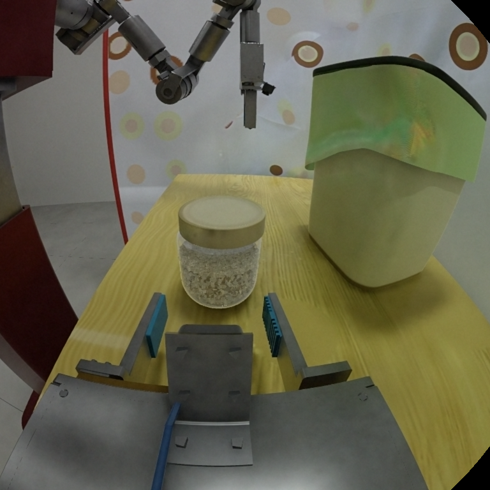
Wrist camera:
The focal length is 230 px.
[request] Question for the scene: gripper goes 10 centimetres ahead in its facing direction — is the beige jar lid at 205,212 still beyond it? Write 1 for yes and 0 for no.
[reply] 0
[request] the green trash bag liner relative to the jaws, all three axes please
Measure in cm.
[reply] Right by 18.0 centimetres, up by 17.0 centimetres, forward by 1.0 centimetres
[request] How far do the arm's fingertips sit from point 25,309, in cm?
[reply] 25.3 centimetres
